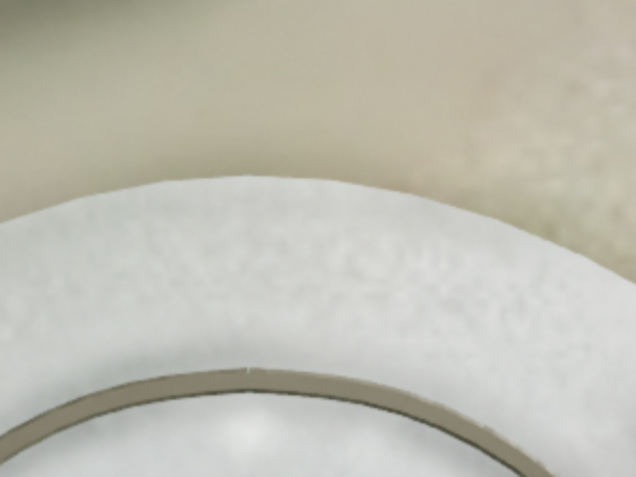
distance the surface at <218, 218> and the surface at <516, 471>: 2.1 cm
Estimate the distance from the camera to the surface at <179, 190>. 10.4 cm
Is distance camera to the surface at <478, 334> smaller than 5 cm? No
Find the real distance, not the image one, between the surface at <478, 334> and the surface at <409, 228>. 0.7 cm
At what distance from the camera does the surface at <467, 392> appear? 10.3 cm
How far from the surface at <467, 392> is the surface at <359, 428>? 0.6 cm
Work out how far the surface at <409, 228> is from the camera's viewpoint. 10.4 cm
